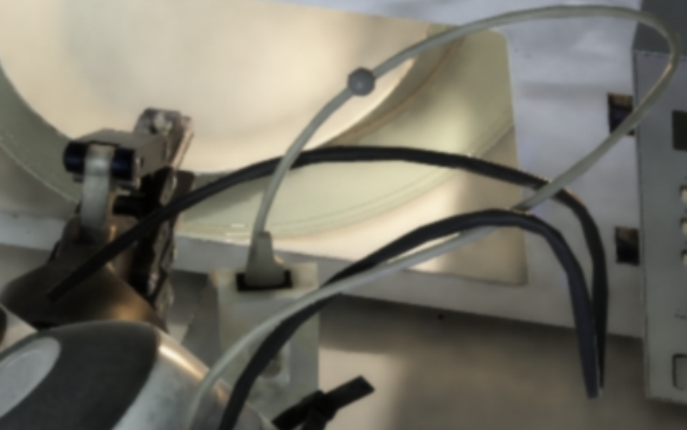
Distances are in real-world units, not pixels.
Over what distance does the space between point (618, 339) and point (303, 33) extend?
180 millimetres

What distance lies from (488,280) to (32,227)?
190mm

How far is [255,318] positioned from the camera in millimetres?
1323

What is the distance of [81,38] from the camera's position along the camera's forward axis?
1.585 m

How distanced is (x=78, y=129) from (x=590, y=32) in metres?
0.273

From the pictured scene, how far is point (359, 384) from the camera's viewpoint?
1.239 m

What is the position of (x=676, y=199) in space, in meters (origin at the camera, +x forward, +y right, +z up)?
(1.386, 0.120, 0.006)

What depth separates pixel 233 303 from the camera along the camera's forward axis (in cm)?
131.8

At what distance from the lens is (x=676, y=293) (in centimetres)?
144.1

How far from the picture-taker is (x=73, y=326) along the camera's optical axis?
124.3 centimetres

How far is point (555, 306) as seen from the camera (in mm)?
1523

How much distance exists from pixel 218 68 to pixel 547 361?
0.590ft

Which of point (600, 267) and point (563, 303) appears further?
point (563, 303)

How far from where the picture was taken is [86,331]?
1.236 m

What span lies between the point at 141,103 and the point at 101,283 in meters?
0.190

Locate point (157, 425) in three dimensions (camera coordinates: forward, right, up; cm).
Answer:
(120.8, -5.8, -6.6)

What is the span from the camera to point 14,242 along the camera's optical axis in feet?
5.170

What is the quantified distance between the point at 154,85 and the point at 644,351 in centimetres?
23.7

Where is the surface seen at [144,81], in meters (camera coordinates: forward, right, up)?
(1.570, -0.082, 0.054)
